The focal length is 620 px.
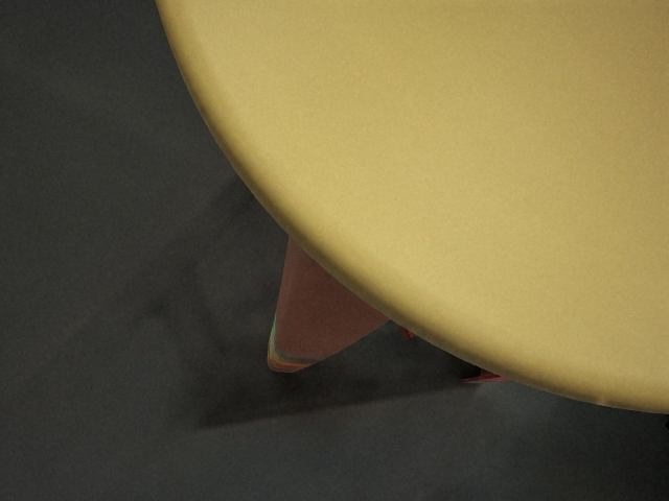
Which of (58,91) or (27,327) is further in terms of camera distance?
(58,91)

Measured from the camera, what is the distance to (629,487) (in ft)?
2.59

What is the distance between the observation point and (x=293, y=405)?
77.9cm

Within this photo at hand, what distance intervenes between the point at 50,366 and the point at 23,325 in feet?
0.21

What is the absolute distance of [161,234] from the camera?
31.93 inches

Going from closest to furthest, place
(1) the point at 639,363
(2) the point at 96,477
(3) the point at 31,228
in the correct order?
1. (1) the point at 639,363
2. (2) the point at 96,477
3. (3) the point at 31,228

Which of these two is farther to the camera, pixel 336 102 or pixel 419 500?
pixel 419 500

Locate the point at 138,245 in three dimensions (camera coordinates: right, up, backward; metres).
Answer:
(-0.256, 0.006, -0.806)

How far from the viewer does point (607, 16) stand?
182mm

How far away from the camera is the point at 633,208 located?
17.0 cm

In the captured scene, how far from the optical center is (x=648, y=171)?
0.567ft

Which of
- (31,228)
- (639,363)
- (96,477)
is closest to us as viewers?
(639,363)

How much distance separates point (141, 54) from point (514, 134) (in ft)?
2.61

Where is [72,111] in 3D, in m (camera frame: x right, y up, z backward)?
(-0.354, 0.189, -0.836)

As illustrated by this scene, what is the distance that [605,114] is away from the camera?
17.6cm

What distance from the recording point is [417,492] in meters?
0.77

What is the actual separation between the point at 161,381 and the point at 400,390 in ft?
0.99

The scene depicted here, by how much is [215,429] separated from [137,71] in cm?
49.4

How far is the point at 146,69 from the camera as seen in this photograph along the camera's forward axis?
85.6 centimetres

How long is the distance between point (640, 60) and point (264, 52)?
0.356 feet

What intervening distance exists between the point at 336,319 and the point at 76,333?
1.815 feet

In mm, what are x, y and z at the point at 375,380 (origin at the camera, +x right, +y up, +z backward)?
(53, -167, -793)

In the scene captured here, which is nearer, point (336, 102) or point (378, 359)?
point (336, 102)
